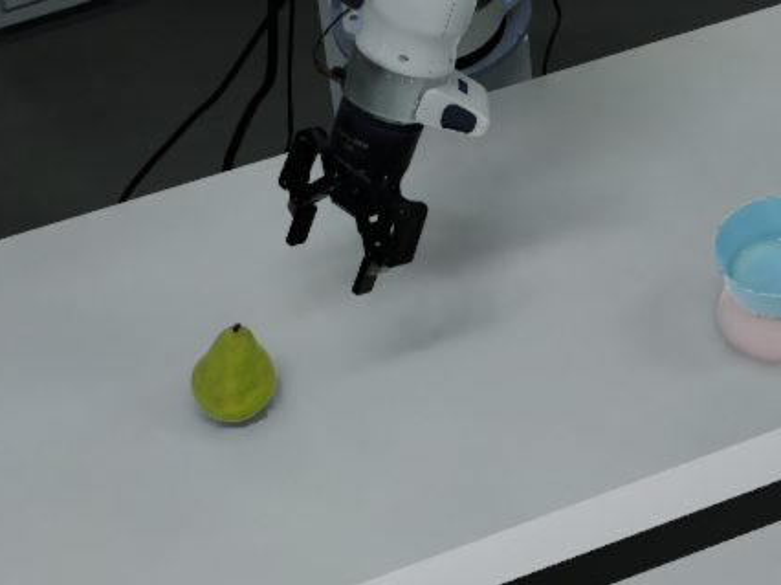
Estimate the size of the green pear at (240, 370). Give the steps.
Real size ~ 7.9 cm
Endpoints: (207, 413), (261, 345)
Size in pixels = sqrt((261 - 207)**2 + (413 - 345)**2) = 87 px
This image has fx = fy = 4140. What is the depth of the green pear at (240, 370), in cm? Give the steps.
Distance = focal length * real size / size in pixels = 4140 * 7.9 / 87 = 375.9 cm
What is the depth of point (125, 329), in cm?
382.0
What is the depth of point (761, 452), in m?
2.078
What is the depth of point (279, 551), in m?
3.652
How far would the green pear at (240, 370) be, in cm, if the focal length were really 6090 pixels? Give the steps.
Distance = focal length * real size / size in pixels = 6090 * 7.9 / 87 = 553.0 cm
